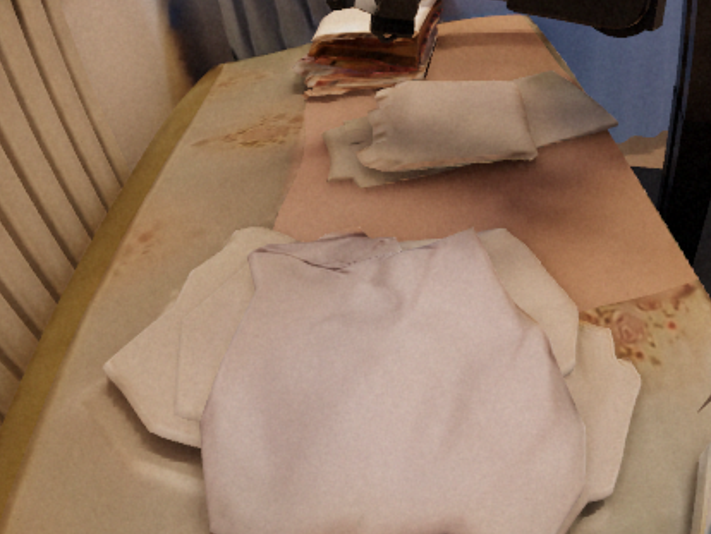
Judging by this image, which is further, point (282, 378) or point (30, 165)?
point (30, 165)

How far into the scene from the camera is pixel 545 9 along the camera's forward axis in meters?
0.502

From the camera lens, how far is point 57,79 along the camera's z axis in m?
0.819

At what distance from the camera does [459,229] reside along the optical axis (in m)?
0.678

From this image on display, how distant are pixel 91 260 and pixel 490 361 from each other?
689 mm

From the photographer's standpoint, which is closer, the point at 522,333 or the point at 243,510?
the point at 243,510

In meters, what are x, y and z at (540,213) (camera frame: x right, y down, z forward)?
(0.246, -0.069, 0.663)

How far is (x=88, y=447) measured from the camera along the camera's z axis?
54.7cm

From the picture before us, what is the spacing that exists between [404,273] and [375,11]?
1.436 feet

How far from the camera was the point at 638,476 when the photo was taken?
391mm

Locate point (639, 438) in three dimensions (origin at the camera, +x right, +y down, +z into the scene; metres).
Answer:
(0.256, 0.165, 0.415)

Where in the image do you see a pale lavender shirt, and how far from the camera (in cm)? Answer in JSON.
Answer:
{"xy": [445, 445], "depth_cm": 40.1}

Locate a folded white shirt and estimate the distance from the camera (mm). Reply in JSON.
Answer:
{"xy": [431, 114], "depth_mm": 824}

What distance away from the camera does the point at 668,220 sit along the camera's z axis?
2.847ft

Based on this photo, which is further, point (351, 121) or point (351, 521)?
point (351, 121)

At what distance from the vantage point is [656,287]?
21.00 inches

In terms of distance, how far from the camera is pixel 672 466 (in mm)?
386

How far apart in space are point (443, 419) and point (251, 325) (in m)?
0.245

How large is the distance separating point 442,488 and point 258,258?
0.385 m
